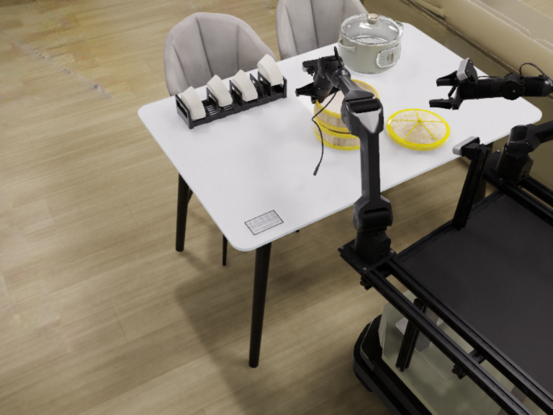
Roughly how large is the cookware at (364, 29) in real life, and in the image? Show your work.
True span ≈ 23.1 cm
Opposite edges: (340, 29), (401, 29)
Span in the image = 401 − 340 = 61 px
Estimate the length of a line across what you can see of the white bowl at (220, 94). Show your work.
True span ≈ 10.6 cm
Opposite edges: (211, 79), (228, 105)
Span in the image = √((228 − 211)² + (105 − 79)²) = 31 px
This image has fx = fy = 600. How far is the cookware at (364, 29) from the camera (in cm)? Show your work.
Depth = focal length × true span ÷ span in the image = 600 × 23.1 ÷ 61 = 227.2 cm
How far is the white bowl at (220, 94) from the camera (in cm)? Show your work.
Depth = focal length × true span ÷ span in the image = 600 × 10.6 ÷ 31 = 205.2 cm
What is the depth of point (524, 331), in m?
1.53
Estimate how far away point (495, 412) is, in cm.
179.3
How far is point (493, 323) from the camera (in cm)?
155.1
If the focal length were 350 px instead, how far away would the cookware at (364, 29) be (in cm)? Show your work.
Depth = focal length × true span ÷ span in the image = 350 × 23.1 ÷ 61 = 132.5 cm
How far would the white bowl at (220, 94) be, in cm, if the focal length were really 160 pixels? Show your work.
Depth = focal length × true span ÷ span in the image = 160 × 10.6 ÷ 31 = 54.7 cm
